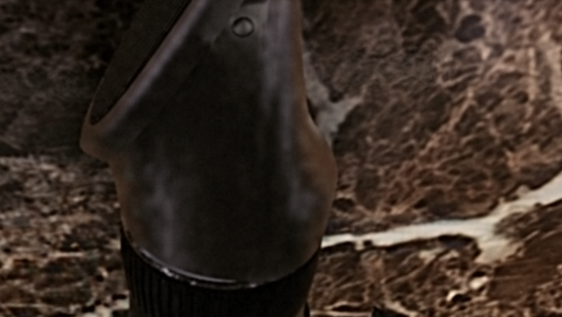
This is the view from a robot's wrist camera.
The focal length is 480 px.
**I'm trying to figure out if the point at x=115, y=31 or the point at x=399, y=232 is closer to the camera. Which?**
For the point at x=115, y=31 versus the point at x=399, y=232, closer to the camera is the point at x=115, y=31.

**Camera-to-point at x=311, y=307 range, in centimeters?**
The scene depth at the point at x=311, y=307 is 15.0 cm.

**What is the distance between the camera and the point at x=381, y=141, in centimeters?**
The point at x=381, y=141 lies at roughly 12.1 cm from the camera.

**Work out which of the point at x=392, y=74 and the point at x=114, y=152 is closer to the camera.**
Out of the point at x=392, y=74 and the point at x=114, y=152, closest to the camera is the point at x=114, y=152.

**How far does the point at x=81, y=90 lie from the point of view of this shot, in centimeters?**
The distance from the camera to the point at x=81, y=90 is 10.0 cm.

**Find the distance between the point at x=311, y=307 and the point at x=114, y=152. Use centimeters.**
The estimated distance from the point at x=114, y=152 to the point at x=311, y=307 is 10.0 cm.

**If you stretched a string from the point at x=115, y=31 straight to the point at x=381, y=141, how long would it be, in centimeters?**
Going straight from the point at x=115, y=31 to the point at x=381, y=141 covers 6.7 cm.

